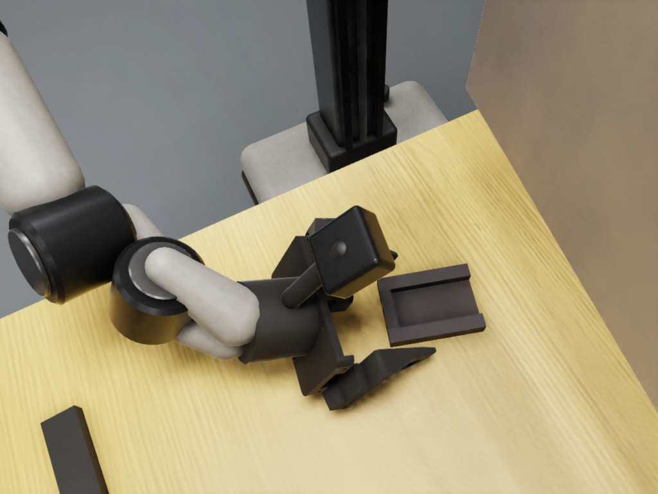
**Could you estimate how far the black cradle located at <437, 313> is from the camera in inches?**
around 17.7 inches

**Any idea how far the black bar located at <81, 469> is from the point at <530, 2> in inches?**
around 17.0 inches

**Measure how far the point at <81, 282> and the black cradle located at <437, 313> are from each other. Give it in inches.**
around 10.7 inches

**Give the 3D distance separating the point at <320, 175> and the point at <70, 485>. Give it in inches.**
around 33.8 inches

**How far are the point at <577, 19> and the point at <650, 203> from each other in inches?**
around 3.5 inches

